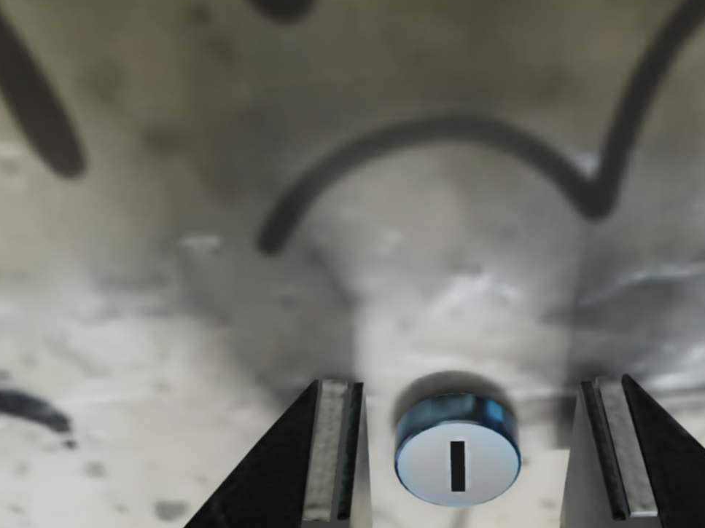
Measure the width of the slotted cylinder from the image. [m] About 0.017 metres
